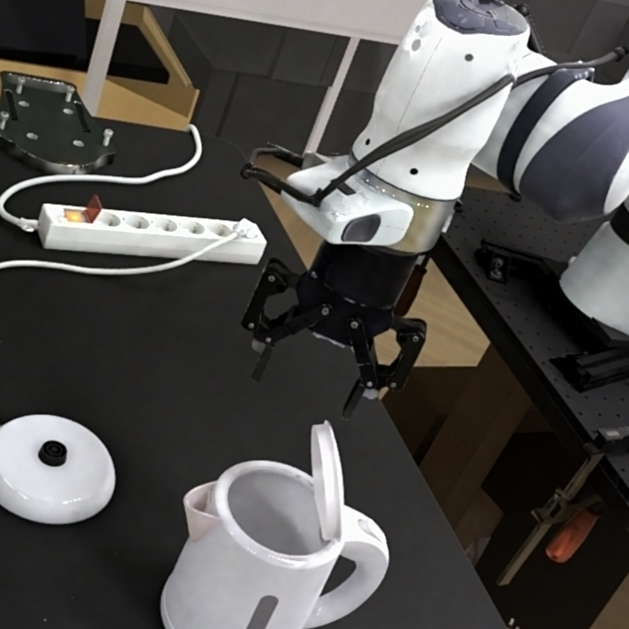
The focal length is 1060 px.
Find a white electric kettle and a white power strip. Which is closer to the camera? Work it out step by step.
White electric kettle: pixel (255, 621), depth ≈ 91.4 cm
White power strip: pixel (72, 228), depth ≈ 139.5 cm
Comparison: 91.4 < 139.5
Closer: white electric kettle
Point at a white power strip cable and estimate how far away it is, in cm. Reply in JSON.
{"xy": [6, 193], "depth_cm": 146.1}
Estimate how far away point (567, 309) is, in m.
1.47
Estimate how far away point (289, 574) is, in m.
0.89
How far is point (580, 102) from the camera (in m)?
0.77
